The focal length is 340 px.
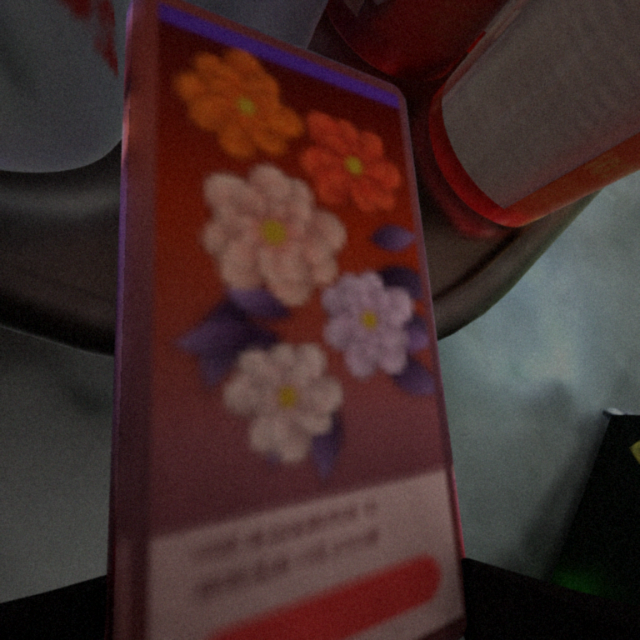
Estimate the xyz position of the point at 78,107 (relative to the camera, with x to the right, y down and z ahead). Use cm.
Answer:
(-8.3, -7.3, 11.6)

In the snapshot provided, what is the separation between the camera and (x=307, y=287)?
0.235 ft

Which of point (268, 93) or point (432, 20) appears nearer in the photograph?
point (268, 93)

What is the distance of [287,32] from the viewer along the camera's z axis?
0.174 m

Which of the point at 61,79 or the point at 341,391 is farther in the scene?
the point at 61,79

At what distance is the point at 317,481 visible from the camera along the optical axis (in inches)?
2.55

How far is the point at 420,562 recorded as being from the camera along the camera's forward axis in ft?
0.233

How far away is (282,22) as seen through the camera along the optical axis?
0.550ft

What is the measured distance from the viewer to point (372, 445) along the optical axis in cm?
7.1

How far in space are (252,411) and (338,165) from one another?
60 mm

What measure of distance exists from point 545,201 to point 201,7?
0.707 ft

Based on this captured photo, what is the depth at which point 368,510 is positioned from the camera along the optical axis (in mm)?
68

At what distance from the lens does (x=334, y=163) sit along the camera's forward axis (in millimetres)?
81

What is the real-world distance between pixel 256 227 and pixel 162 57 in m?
0.038

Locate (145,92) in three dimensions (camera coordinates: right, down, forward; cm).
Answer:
(-3.4, -4.4, 6.5)

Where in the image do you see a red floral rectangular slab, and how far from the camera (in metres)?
(239,469), 0.059 metres

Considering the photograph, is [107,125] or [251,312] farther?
[107,125]

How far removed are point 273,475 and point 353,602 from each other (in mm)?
29
